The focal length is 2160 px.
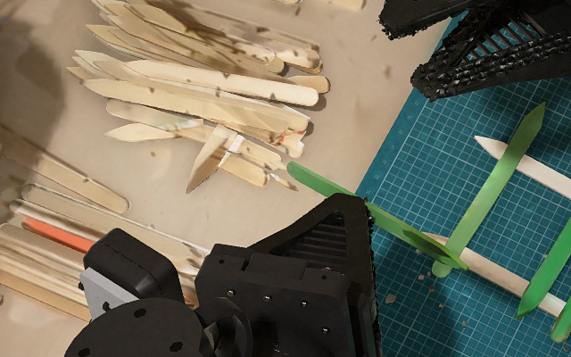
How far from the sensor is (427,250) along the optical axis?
0.961 m

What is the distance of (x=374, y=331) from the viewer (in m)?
0.937

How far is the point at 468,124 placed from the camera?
117.7 centimetres

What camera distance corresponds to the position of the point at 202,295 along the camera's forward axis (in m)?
0.904

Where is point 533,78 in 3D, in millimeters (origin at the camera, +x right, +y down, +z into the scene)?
(108, -43, 942)

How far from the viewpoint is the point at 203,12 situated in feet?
3.939

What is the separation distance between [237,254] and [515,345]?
0.263 metres

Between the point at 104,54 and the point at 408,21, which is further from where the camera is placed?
the point at 104,54

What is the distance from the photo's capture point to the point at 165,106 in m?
1.162

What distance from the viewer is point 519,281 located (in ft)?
3.735

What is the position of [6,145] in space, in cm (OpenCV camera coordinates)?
(-15.0, -1.8, 116.6)

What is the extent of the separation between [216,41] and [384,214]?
0.242 meters

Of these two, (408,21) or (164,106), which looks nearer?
(408,21)

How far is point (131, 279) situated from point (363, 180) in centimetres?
26.2

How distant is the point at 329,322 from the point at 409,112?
0.309 metres

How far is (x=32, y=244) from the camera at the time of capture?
114.0 cm
